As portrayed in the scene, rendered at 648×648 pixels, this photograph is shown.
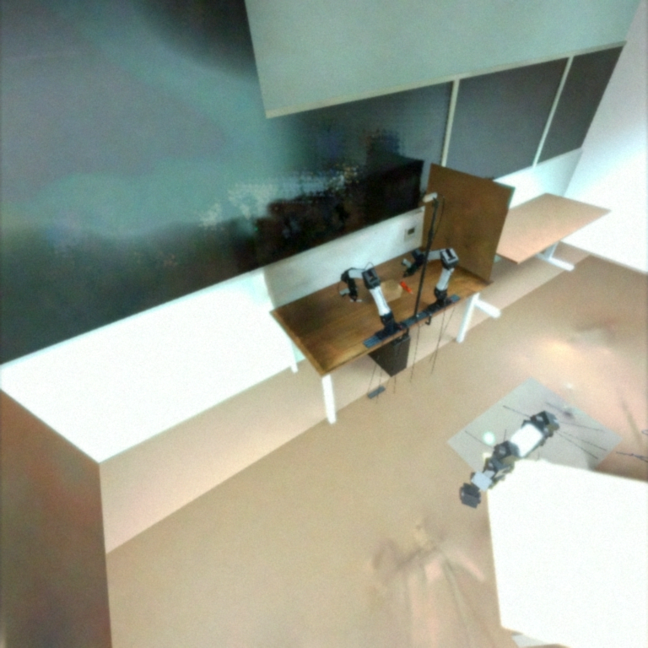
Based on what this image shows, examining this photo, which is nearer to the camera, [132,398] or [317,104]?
[317,104]

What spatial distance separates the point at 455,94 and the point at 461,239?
107.1 centimetres

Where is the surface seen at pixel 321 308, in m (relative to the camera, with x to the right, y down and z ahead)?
(-0.017, -0.126, 2.517)

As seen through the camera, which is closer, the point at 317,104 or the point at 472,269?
the point at 317,104

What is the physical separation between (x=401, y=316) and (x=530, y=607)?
1.65 m

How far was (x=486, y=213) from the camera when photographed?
231.8cm

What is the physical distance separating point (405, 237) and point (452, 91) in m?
1.11

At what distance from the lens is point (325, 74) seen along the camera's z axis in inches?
72.78

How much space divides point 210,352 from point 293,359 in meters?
0.75

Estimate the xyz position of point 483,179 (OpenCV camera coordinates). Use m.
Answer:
(1.143, -1.040, 2.238)

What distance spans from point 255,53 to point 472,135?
1.97 m

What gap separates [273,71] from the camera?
1706 mm

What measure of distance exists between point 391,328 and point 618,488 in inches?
53.24

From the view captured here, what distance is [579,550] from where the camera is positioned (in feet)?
4.14

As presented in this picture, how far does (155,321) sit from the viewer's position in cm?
208.9

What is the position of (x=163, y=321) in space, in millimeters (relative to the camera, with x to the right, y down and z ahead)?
(-1092, -14, 2117)

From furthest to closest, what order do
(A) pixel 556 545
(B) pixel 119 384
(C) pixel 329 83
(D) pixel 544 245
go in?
(D) pixel 544 245, (B) pixel 119 384, (C) pixel 329 83, (A) pixel 556 545

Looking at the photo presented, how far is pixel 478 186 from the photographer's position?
2.29 m

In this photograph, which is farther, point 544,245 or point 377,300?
point 544,245

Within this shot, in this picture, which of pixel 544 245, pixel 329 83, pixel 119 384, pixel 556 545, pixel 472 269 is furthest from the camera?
pixel 544 245

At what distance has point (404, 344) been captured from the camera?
8.704 feet

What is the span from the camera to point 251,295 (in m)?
2.38

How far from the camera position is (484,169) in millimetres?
3016
